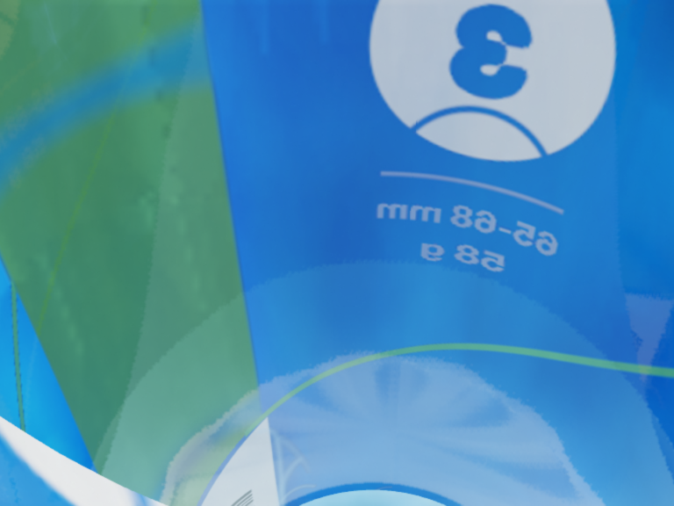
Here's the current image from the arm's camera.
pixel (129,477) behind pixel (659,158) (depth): 24mm
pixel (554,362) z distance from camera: 107mm
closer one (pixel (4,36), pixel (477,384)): pixel (4,36)
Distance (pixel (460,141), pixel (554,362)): 38mm
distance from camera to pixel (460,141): 93mm
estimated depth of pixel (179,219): 92mm
